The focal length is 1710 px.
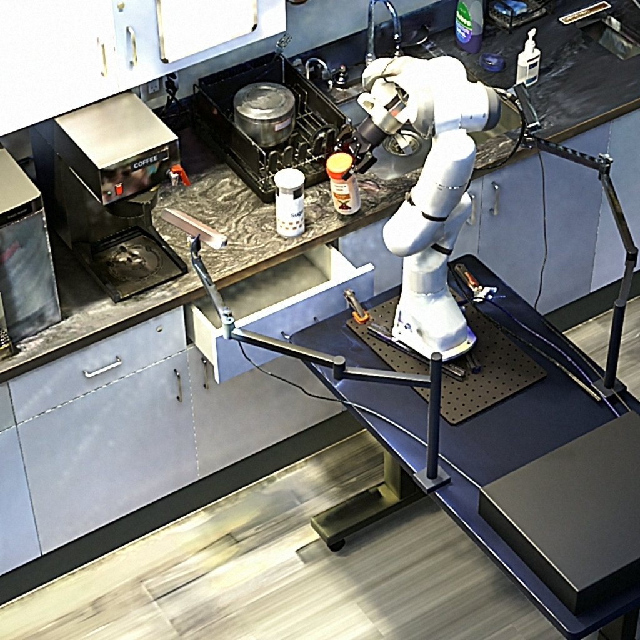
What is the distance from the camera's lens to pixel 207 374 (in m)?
4.667

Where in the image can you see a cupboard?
(129, 427)

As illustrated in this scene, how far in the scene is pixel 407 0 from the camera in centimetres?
515.1

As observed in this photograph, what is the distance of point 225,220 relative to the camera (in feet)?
15.172

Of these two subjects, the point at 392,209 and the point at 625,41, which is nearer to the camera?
the point at 392,209

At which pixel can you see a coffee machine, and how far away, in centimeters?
(119, 244), 453.5 centimeters

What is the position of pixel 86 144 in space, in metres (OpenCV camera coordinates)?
(-0.567, -0.427, 4.143)

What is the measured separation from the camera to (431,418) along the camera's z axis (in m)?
3.892

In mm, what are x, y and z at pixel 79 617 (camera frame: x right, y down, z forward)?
(-667, 824, 4724)

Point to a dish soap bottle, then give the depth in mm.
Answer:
(473, 34), 5135 mm

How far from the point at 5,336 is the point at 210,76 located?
1038mm

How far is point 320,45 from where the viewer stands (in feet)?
16.589

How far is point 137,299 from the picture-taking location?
4.396 m

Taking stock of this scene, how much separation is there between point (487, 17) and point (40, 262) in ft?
6.066

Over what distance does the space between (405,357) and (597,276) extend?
4.290 ft

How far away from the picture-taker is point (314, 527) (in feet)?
15.926

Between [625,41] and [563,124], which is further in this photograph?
[625,41]

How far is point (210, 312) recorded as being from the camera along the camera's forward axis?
4.630 metres

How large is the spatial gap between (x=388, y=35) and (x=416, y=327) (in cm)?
124.0
